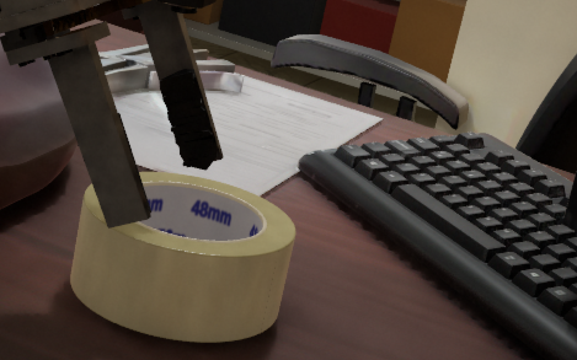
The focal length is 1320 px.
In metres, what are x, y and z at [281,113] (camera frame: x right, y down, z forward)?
(-0.006, -0.053, 1.053)

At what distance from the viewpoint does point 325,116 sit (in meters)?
1.07

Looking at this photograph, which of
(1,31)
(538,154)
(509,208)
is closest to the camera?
(1,31)

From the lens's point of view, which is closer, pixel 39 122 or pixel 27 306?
pixel 27 306

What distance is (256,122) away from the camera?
1.02 m

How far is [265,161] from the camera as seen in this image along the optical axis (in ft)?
3.06

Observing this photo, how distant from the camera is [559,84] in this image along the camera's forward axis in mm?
1612

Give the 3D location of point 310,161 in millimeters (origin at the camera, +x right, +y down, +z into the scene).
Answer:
(15, -13, 921)

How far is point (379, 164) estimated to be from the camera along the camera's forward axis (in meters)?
0.90

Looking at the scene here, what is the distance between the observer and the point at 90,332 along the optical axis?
64.0 cm

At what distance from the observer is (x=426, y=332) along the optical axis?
2.358 ft

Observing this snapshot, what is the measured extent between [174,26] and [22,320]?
0.538 ft

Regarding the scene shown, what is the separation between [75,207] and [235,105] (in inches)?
11.29

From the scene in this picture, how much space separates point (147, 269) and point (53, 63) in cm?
11.8

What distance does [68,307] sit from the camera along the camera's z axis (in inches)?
25.97

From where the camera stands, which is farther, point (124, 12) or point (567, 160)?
point (567, 160)

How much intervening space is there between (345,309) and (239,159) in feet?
0.74

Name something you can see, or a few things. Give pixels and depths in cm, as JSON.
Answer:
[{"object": "tape roll", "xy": [182, 273], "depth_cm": 63.6}, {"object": "black chair", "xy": [378, 69], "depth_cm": 172.5}]
